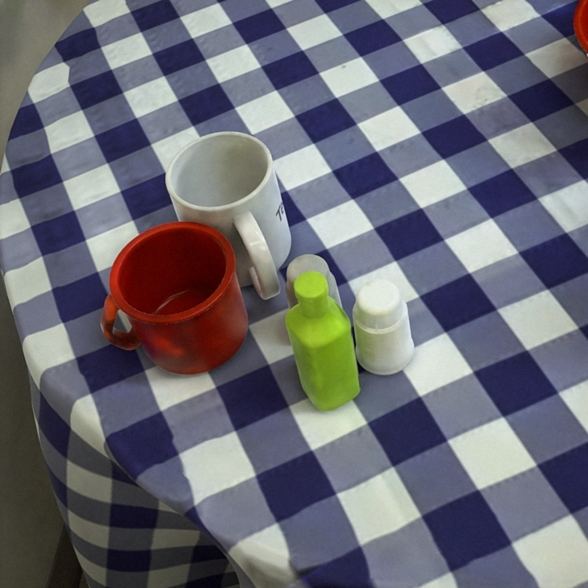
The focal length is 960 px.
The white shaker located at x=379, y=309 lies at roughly 65.6 cm from the camera.
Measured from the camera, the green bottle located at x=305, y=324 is 63.2 cm away.
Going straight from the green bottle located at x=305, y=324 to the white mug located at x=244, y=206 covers 12.0 cm.
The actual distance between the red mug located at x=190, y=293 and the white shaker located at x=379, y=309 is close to 18.4 cm.
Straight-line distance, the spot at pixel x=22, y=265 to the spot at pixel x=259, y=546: 34.2 cm.
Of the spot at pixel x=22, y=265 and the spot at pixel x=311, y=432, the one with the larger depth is the spot at pixel x=22, y=265.
